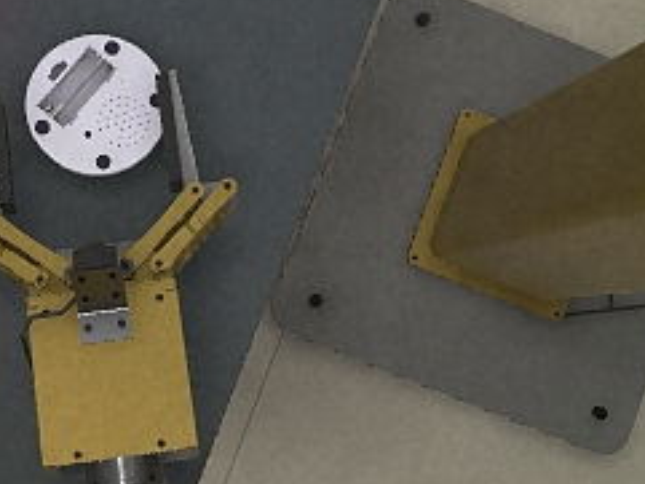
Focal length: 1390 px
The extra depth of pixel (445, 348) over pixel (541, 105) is twenty-seven centimetres.
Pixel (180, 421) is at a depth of seventy-three centimetres.
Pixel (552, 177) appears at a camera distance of one hundred twenty-two centimetres.
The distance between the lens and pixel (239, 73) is eighty-nine centimetres.
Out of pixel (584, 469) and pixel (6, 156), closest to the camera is pixel (6, 156).
